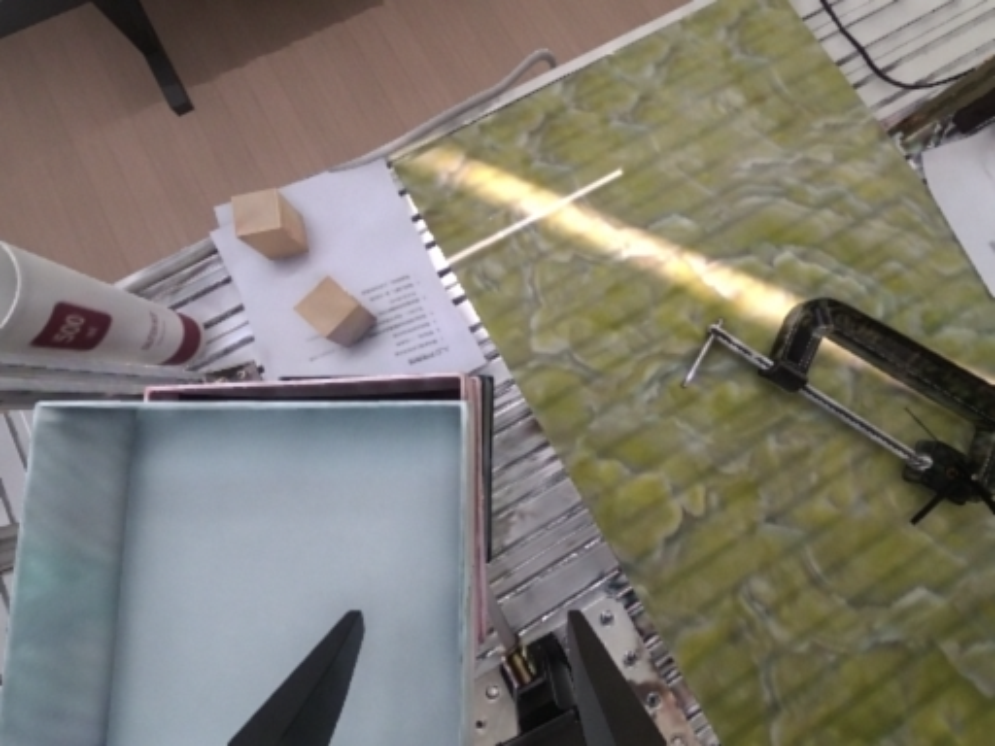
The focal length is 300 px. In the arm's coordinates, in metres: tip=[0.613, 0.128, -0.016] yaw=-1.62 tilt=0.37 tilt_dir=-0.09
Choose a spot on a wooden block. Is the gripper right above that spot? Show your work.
Wooden block: at (329, 317)
Where the gripper would land: (467, 605)
Offset right in the image ~ -0.158 m
Offset up in the image ~ 0.160 m
Image right, in the arm's axes = (cos(yaw), sin(yaw)) = (cos(-1.62), sin(-1.62)) = (-0.049, -0.999)
Image up, in the arm's axes = (-sin(yaw), cos(yaw)) = (0.999, -0.049)
Move = offset right * image right + offset up * image up = -0.158 * (-0.049, -0.999) + 0.160 * (0.999, -0.049) = (0.168, 0.150) m
Target = tip + move = (0.613, 0.128) + (0.168, 0.150) = (0.781, 0.278) m
Length of the move = sqrt(0.168**2 + 0.150**2) = 0.225 m
Lined up (within 0.02 m)? 0.225 >= 0.02, so no
